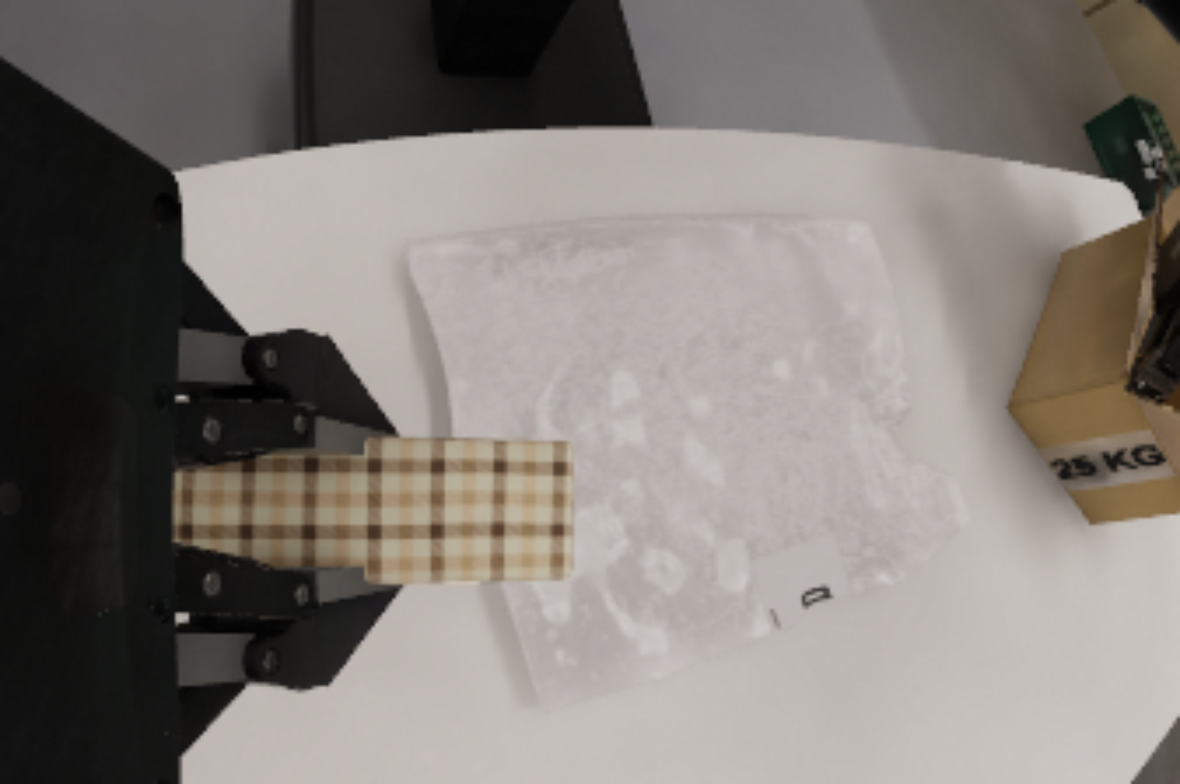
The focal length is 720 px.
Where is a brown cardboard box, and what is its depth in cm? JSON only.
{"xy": [1087, 383], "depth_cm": 43.3}
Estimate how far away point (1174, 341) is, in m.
0.365
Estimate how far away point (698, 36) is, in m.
1.482
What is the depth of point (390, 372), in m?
0.279
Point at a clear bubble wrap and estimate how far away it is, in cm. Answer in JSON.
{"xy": [719, 397], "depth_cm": 33.9}
